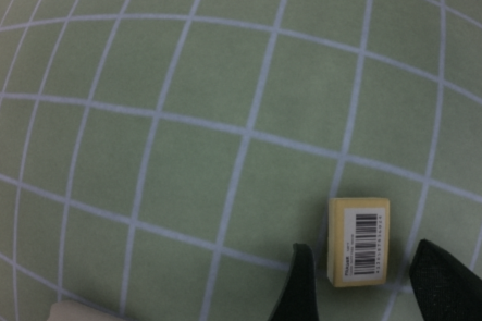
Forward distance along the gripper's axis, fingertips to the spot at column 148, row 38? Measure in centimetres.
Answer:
5.3
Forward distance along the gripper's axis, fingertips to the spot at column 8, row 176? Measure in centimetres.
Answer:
2.2
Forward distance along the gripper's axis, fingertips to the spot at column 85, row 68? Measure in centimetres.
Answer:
4.8
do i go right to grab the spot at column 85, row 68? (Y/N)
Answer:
N
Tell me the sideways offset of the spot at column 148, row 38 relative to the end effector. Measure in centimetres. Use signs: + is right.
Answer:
-9.6
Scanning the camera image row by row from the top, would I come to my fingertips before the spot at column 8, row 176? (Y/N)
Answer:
N
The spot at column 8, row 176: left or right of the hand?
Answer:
left
